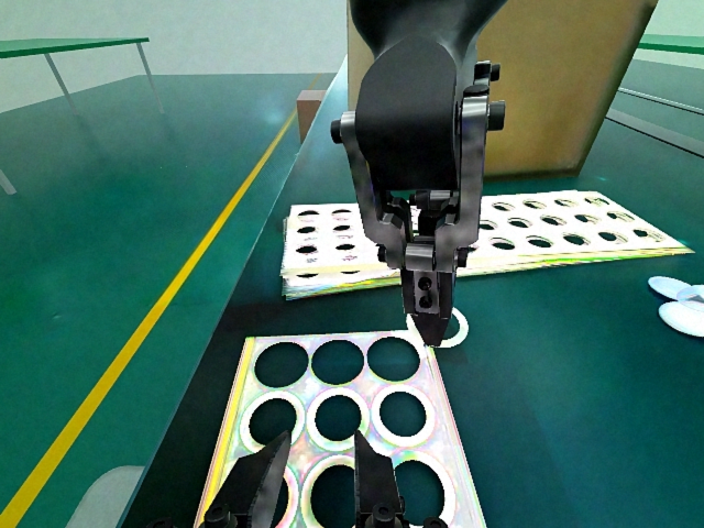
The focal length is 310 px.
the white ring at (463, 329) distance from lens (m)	0.169
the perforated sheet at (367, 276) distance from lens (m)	0.256
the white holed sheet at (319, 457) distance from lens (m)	0.151
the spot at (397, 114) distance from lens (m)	0.075
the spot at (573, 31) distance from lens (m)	0.316
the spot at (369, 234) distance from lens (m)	0.107
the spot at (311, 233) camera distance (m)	0.309
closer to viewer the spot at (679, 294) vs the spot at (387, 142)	spot at (387, 142)
